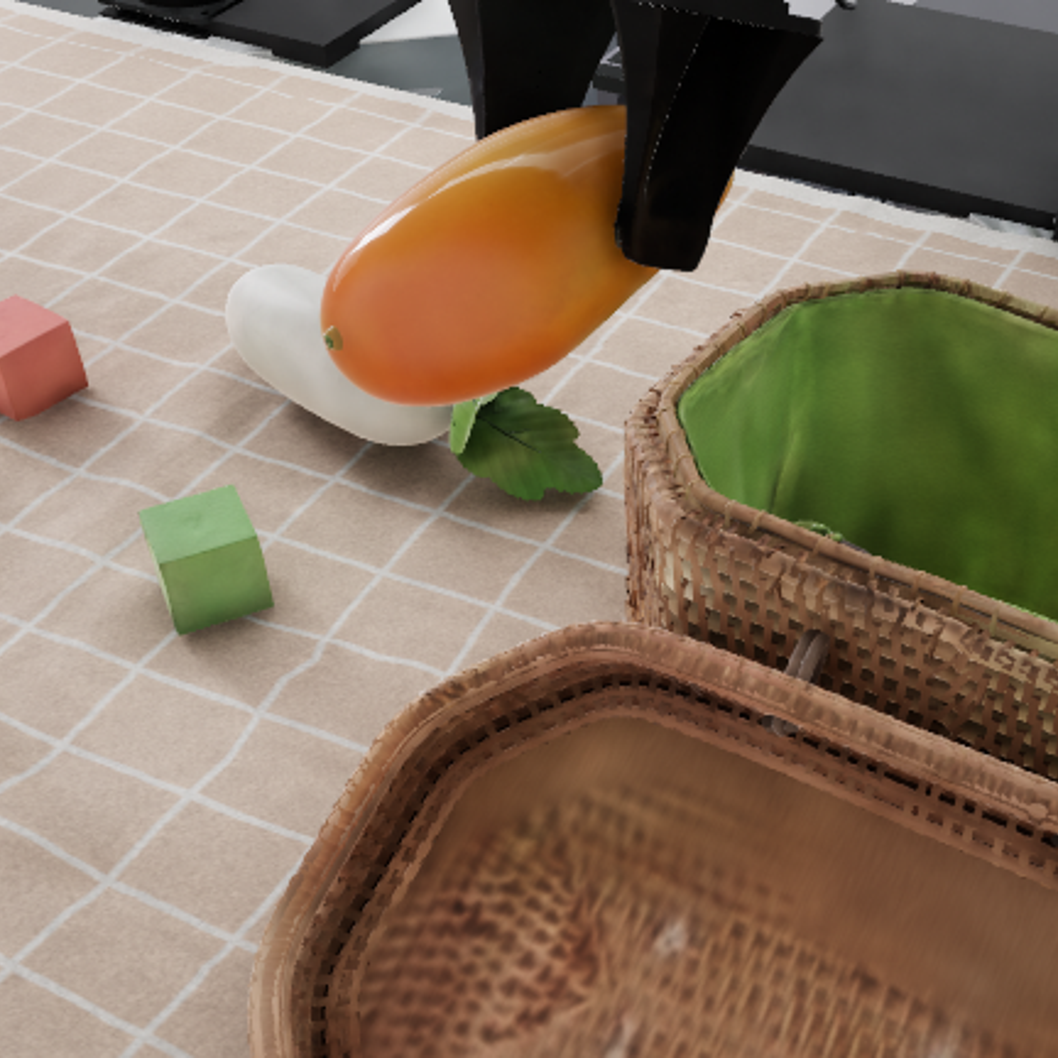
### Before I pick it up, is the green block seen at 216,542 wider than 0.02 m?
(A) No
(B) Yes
B

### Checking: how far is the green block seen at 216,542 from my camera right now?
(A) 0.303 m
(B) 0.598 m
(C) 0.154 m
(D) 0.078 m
B

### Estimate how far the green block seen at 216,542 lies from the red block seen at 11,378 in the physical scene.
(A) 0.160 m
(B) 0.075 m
A

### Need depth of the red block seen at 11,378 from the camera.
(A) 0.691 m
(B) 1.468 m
A

